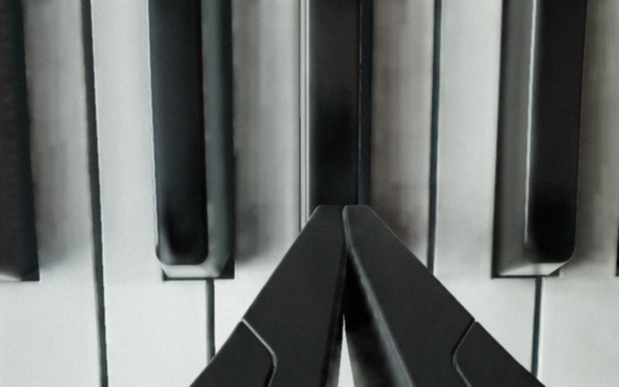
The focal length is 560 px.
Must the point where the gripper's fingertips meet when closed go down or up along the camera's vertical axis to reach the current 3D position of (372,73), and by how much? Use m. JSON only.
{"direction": "up", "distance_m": 0.031}

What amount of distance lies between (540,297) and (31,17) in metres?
0.121

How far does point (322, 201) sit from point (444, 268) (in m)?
0.034

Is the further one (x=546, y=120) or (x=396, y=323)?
(x=546, y=120)

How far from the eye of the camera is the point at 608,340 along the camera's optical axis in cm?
12.3

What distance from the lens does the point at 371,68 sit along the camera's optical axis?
4.54 inches

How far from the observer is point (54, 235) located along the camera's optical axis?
0.118 metres

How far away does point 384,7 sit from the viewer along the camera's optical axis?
4.47 inches

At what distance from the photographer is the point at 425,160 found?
117 millimetres

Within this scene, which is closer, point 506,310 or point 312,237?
point 312,237

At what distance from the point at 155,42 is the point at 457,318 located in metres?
0.073

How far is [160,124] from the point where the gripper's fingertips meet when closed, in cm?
3.9

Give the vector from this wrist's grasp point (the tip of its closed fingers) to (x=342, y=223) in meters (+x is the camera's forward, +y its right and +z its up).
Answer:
(-0.011, 0.000, 0.002)

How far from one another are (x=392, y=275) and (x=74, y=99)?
0.257 ft

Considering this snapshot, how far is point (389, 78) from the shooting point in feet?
0.378

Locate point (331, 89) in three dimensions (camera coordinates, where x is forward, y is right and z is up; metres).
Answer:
(0.103, 0.004, 0.019)

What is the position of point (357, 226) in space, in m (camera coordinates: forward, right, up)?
(0.085, 0.007, -0.005)

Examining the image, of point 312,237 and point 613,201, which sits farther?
point 613,201

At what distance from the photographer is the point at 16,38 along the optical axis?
115 mm

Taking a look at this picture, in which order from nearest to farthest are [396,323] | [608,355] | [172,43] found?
[396,323] < [172,43] < [608,355]

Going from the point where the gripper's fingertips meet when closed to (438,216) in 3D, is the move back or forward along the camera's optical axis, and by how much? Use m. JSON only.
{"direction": "forward", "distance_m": 0.021}

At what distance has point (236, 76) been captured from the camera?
0.376 ft

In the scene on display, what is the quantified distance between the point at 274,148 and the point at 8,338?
70 mm

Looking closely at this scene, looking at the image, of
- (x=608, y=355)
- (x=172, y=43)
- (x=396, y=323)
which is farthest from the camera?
(x=608, y=355)

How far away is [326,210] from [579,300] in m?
0.067

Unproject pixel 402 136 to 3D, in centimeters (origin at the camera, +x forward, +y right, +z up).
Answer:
(11.7, 1.9, 1.2)

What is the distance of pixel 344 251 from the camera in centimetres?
7.8
